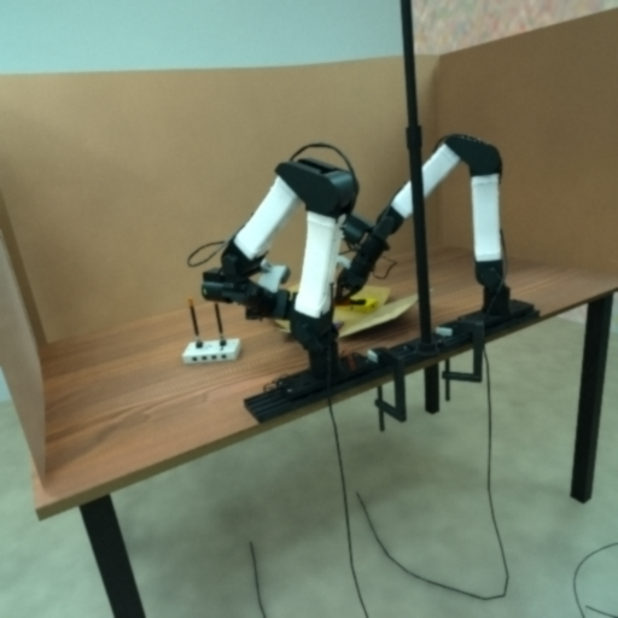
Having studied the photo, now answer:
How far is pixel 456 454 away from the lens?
6.560 feet

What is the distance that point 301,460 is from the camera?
2067 millimetres

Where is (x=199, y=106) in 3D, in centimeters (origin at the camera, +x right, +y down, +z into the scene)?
(-33.5, -62.0, 149.6)

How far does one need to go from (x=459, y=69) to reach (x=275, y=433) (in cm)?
169.5

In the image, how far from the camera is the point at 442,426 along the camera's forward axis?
7.195 feet

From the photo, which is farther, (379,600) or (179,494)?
(179,494)

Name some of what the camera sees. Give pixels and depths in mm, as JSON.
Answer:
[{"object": "router", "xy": [197, 353], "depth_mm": 1187}]

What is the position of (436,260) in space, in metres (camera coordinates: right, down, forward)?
(0.489, -0.188, 1.872)

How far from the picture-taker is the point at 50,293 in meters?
1.408

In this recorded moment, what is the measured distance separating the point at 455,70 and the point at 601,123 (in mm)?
604

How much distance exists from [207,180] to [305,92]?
458mm

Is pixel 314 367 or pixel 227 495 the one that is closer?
pixel 314 367

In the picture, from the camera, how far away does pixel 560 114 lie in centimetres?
151.5

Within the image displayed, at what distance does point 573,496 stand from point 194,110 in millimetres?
1807

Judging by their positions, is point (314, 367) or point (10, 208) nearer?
point (314, 367)

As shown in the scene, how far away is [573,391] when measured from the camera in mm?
2354

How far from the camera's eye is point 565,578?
4.655 feet

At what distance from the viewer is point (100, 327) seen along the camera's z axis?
1507 mm
